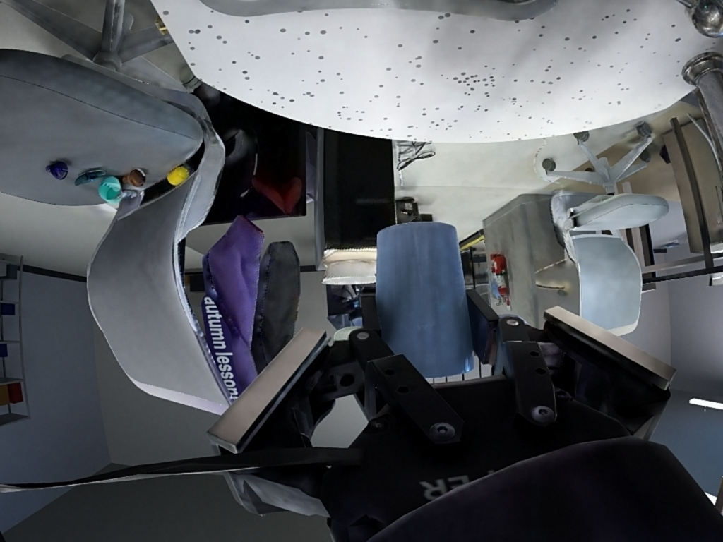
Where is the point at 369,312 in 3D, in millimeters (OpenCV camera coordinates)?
(3, 18, 148)

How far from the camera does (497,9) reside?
13.9 centimetres

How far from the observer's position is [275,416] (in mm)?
87

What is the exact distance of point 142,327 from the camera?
63.4 centimetres

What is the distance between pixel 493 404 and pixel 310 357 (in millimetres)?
56

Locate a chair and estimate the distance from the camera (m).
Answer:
(611,305), 1.487 m

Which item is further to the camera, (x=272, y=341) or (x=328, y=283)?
(x=328, y=283)

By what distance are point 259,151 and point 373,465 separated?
89.0cm

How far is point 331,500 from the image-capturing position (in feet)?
0.21

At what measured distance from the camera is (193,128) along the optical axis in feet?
1.59

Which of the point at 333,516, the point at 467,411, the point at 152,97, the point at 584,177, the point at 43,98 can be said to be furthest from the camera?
the point at 584,177

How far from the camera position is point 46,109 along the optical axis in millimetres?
296

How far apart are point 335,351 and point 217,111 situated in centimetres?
96.5

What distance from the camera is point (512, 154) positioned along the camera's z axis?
5.183 feet

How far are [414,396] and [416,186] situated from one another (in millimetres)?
2035

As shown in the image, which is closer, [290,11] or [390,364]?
[390,364]

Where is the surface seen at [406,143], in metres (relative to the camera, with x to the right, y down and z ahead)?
(0.196, -0.558, 1.459)

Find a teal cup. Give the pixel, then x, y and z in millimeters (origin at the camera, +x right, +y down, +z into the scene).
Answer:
(111, 193), at (-526, -163, 597)

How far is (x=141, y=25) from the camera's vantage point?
1.957 feet
